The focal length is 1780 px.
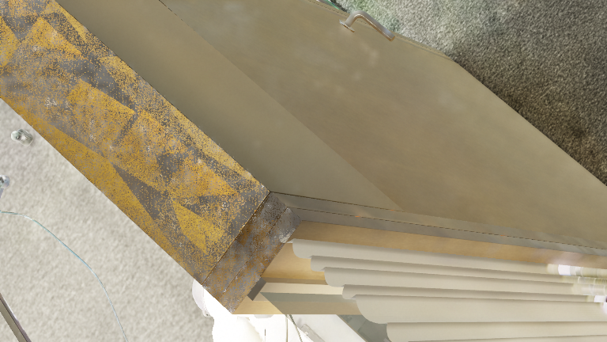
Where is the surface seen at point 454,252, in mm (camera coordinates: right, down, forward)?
(261, 140, 3085)

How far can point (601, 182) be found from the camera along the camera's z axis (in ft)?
17.14

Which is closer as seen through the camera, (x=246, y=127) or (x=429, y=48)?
(x=246, y=127)

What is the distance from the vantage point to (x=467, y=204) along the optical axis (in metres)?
3.44

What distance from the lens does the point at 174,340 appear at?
5.77 m

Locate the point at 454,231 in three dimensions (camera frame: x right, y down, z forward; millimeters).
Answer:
(261, 105, 3084)

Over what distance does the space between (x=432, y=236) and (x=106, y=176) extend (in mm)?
619

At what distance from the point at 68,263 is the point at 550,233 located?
252.2 cm

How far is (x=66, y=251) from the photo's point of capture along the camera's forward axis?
5955 mm

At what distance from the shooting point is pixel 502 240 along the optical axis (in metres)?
3.31

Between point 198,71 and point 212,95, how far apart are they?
103 millimetres

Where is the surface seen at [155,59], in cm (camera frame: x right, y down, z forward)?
(-22.8, -17.0, 273.4)

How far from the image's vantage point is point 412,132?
3.76 meters

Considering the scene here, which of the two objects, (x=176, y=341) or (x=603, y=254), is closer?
(x=603, y=254)

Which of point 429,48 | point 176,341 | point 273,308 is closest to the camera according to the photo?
point 273,308

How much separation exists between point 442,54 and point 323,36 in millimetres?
1363

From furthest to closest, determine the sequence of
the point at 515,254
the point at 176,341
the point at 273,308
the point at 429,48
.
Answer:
the point at 176,341
the point at 429,48
the point at 515,254
the point at 273,308

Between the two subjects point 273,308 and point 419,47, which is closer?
point 273,308

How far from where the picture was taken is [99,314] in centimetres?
588.7

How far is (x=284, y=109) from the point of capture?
3.06 metres

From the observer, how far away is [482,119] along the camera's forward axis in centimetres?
469.0

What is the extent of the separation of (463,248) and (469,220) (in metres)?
0.20

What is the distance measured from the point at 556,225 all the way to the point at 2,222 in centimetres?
264.2
